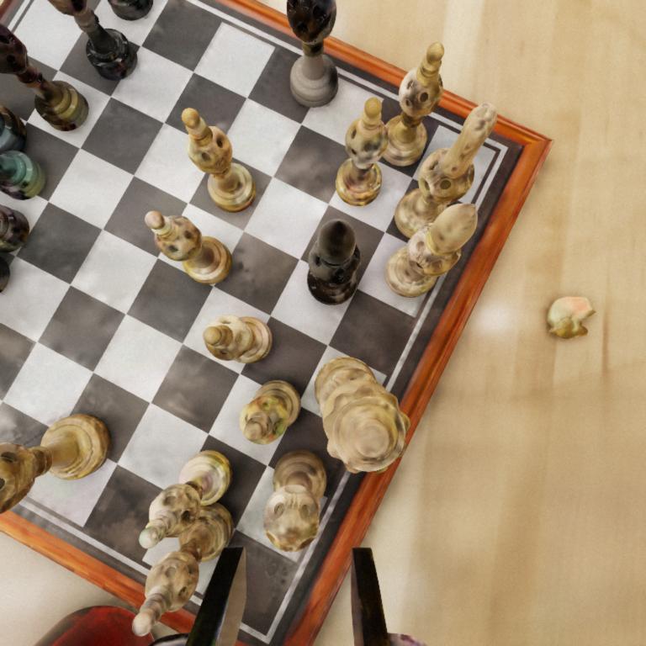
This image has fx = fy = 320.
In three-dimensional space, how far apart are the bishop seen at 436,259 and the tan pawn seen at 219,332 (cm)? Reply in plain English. Measured point to point, the bishop seen at 436,259 and the tan pawn seen at 219,332 are 10.0 centimetres apart.
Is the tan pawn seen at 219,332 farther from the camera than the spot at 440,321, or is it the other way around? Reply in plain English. Of the pair the tan pawn seen at 219,332 and the spot at 440,321, the one farther out is the spot at 440,321.
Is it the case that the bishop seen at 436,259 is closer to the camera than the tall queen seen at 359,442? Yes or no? no
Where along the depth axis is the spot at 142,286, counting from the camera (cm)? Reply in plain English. The spot at 142,286 sits 19.9 centimetres from the camera.
